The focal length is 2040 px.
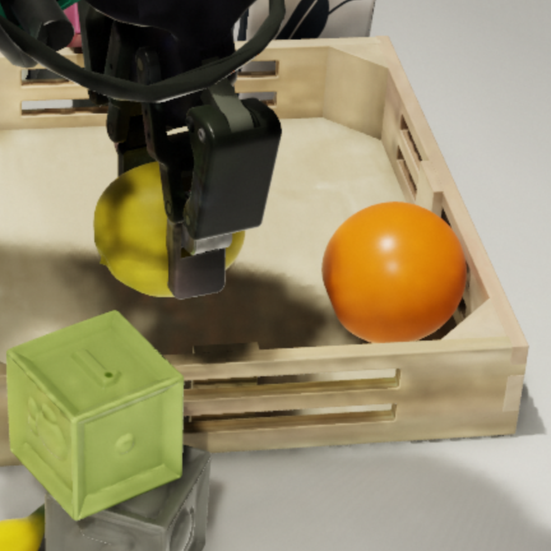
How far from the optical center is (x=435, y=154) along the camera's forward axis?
3.564 ft

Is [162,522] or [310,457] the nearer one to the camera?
[162,522]

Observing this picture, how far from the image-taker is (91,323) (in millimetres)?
856

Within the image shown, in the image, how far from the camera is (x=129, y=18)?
72.3cm

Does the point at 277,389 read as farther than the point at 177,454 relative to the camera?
Yes

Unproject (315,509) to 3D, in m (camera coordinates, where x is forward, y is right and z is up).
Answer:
(0.933, 0.018, -0.106)

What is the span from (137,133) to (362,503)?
223mm

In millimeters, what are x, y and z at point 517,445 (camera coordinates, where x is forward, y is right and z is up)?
(979, 115, -81)

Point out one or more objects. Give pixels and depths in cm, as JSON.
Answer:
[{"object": "yellow lemon", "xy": [135, 248], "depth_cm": 79.5}, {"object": "orange", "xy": [384, 296], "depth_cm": 98.3}, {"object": "yellow-green block", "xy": [110, 401], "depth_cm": 81.6}]

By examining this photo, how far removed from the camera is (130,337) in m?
0.851

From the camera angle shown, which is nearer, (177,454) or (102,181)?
(177,454)

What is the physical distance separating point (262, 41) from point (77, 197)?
1.614ft

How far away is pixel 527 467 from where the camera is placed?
966mm

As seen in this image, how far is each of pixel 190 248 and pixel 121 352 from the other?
0.086 meters

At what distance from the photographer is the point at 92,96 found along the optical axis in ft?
2.712

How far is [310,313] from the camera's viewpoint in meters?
1.045

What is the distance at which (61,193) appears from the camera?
3.680ft

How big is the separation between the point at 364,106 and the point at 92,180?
0.549ft
